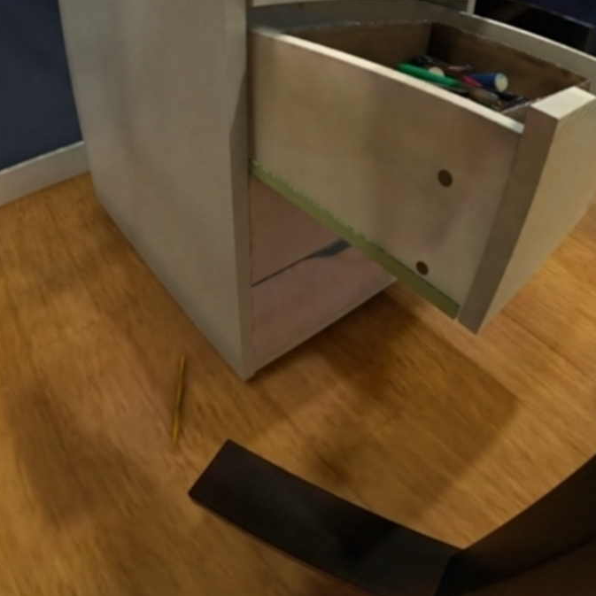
**Question:** Out of pixel (140,573) and pixel (543,259), which is closer in? Answer in a sentence.
**Answer:** Pixel (543,259) sits closer.

**Question:** Out of pixel (388,112) and pixel (252,212), which is closer in? Answer in a sentence.
**Answer:** Pixel (388,112) sits closer.

**Question:** Out of pixel (545,375) and pixel (330,95), which is closer in? Answer in a sentence.
**Answer:** Pixel (330,95) sits closer.

**Question:** At what distance from the camera does pixel (381,270) appear? Answer in a sentence.
**Answer:** It's roughly 67.5 cm from the lens.

**Question:** Using depth, how far is pixel (330,95) from pixel (545,375)? Tell me briefly.
**Answer:** Looks like 59.0 cm.

**Question:** Now find how far pixel (252,212) is from pixel (388,112). Answer in a sentence.
**Answer:** My estimate is 20.3 cm.

